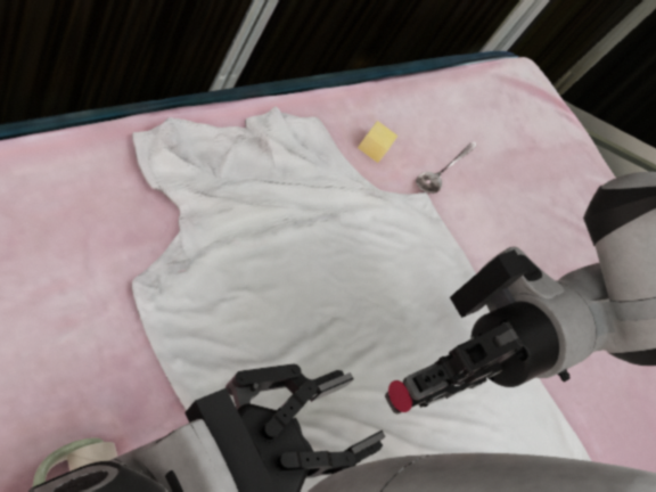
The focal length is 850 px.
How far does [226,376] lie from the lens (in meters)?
0.909

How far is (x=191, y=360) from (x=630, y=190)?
47.4 cm

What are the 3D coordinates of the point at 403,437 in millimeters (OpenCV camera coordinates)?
(86, 218, 964)

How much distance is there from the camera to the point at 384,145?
1150mm

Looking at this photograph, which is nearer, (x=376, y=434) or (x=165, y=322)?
(x=376, y=434)

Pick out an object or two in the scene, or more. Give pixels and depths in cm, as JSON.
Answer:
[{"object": "lint roller", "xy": [62, 453], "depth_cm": 76.8}, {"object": "yellow block", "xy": [380, 141], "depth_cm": 115.1}, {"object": "metal spoon", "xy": [421, 183], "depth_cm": 118.6}]

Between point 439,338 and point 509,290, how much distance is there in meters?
0.221

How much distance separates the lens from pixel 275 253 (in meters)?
1.021

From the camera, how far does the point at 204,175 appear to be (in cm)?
102.0

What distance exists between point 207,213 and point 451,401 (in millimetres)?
368

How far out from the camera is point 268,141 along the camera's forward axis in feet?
3.545

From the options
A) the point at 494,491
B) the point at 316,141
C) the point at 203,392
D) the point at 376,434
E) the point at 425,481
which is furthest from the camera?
the point at 316,141

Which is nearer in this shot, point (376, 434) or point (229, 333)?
point (376, 434)

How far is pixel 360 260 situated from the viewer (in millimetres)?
1067

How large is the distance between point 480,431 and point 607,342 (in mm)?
232

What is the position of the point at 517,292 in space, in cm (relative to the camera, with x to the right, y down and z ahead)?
(18.9, 4.6, 84.6)

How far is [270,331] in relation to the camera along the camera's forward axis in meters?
0.962

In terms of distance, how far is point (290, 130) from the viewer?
1.115m
